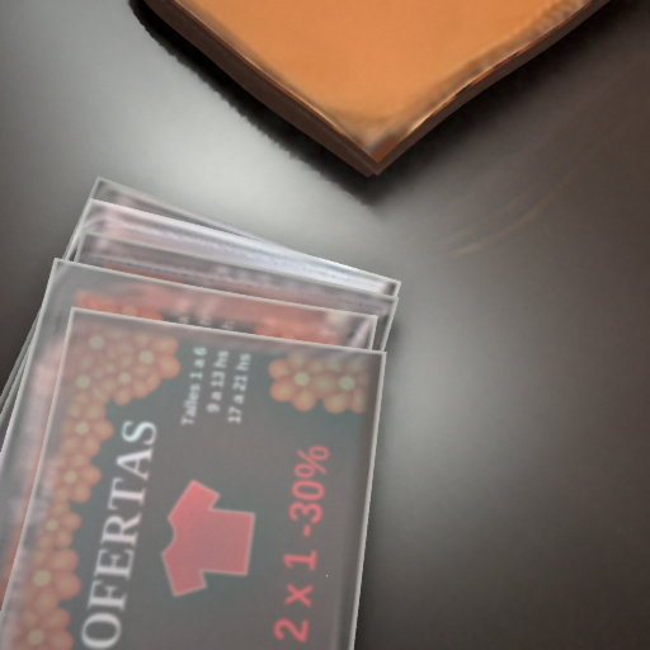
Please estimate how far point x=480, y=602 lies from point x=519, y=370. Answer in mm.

54 mm

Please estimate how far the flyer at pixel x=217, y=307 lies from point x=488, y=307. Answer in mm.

65 mm

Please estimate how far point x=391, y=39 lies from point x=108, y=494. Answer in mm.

125 mm

